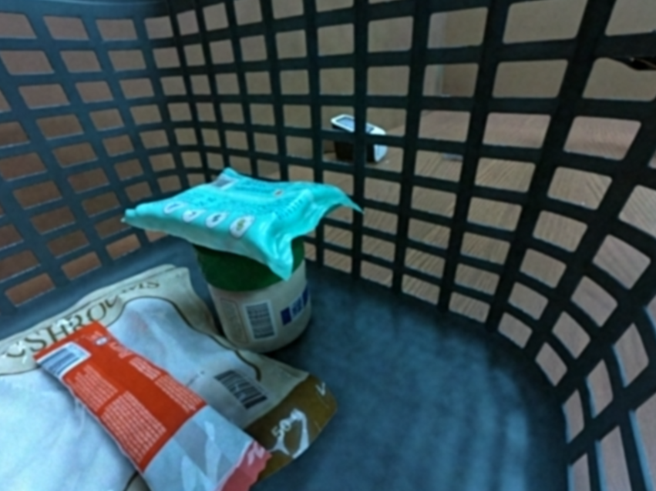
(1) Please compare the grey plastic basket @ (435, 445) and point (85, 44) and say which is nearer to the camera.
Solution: The grey plastic basket @ (435, 445).
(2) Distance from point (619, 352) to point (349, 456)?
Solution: 21.6 cm.
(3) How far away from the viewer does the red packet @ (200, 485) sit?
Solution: 11.2 cm.
